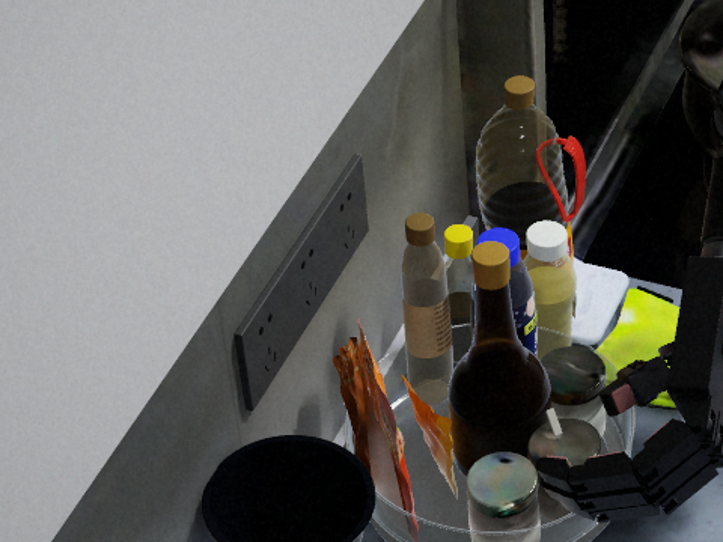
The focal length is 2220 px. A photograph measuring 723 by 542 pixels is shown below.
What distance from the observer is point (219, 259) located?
948 mm

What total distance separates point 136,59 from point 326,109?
0.198m

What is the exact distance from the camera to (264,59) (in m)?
0.945

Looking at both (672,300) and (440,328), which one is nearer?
(440,328)

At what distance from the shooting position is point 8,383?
0.800 meters

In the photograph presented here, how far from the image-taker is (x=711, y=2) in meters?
2.426

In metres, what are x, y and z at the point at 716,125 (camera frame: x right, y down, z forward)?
(0.325, -0.133, 2.033)

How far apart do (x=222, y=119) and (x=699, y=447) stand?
3.526 feet

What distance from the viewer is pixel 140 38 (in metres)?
0.836

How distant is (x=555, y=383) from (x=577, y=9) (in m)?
0.413

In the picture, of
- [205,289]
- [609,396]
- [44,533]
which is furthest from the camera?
[609,396]

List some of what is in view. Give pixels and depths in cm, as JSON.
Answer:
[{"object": "orange seasoning packet", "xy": [398, 482], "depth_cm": 201.4}]

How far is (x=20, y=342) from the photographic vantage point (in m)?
0.802

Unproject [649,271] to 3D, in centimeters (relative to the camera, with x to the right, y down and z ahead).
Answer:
(30.7, 0.1, 236.7)

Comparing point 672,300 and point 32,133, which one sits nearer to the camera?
point 32,133

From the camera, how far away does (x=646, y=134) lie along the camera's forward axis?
2536 millimetres

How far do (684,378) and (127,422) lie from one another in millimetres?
1071

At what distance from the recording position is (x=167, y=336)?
0.917m
